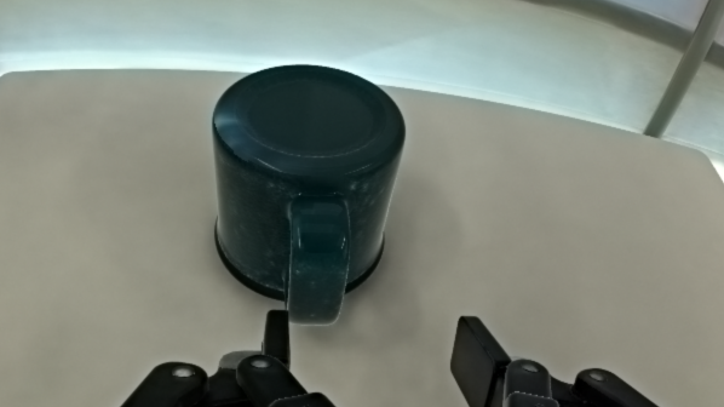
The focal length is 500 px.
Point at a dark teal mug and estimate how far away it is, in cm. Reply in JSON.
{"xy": [331, 161], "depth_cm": 21.1}
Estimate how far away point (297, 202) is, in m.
0.208
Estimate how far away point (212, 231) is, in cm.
30.6
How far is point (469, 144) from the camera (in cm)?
37.8
